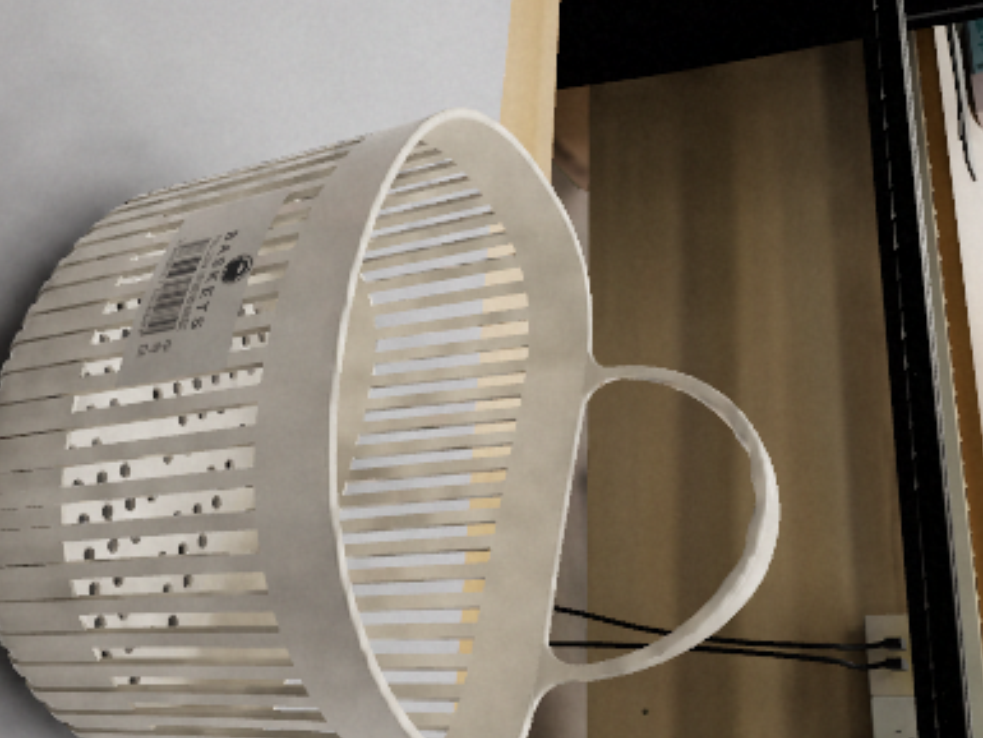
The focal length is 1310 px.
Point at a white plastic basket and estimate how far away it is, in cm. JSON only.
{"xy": [220, 665], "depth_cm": 26.5}
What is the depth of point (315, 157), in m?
0.314
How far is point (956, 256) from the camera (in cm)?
161.0
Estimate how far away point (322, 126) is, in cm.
45.8
